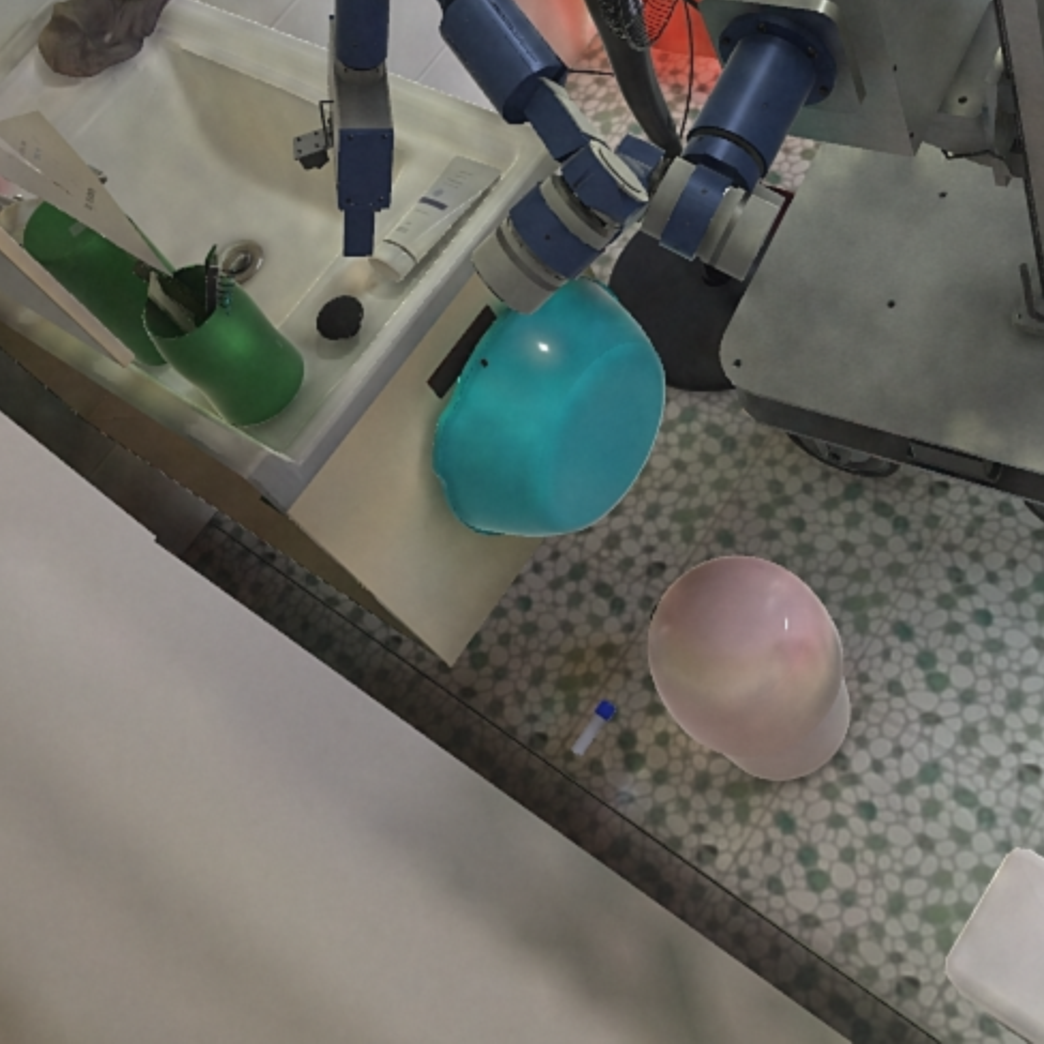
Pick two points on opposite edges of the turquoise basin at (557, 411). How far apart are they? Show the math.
Real size ≈ 30.5 cm
Edges: (495, 534), (614, 295)
Apparent size = √((614 − 495)² + (534 − 295)²) = 267 px
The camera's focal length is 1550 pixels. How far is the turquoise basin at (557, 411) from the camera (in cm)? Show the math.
Depth = focal length × real size / apparent size = 1550 × 30.5 / 267 = 177.1 cm
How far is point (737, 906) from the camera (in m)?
1.988
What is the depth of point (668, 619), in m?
1.891
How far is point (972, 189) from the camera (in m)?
1.998
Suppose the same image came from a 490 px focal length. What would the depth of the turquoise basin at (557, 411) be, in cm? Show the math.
Depth = focal length × real size / apparent size = 490 × 30.5 / 267 = 56.0 cm
